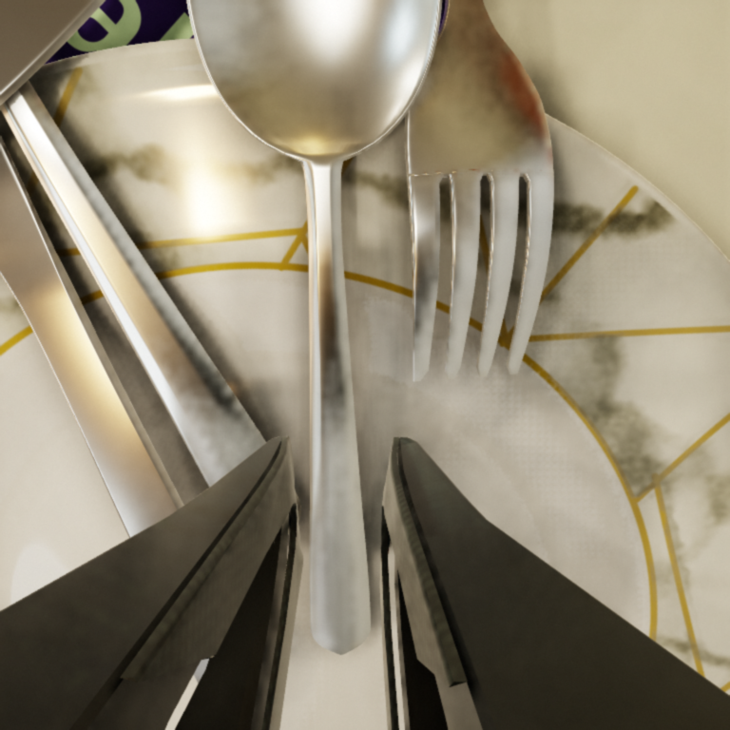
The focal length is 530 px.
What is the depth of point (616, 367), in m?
0.107
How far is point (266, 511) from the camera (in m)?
0.069
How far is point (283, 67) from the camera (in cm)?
8.8
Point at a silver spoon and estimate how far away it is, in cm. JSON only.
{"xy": [280, 78], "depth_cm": 8.8}
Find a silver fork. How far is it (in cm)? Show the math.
Position in the image: (468, 141)
Edges: (407, 191), (554, 185)
Apparent span = √((554 - 407)² + (191 - 185)²) = 147 px
Real span ≈ 2.5 cm
Distance from the camera = focal length × real span / apparent span = 530 × 2.5 / 147 = 9.0 cm
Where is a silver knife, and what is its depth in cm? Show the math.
Position in the image: (20, 241)
Edges: (41, 348), (91, 323)
Apparent span = √((91 - 41)² + (348 - 323)²) = 56 px
Real span ≈ 1.0 cm
Distance from the camera = focal length × real span / apparent span = 530 × 1.0 / 56 = 9.5 cm
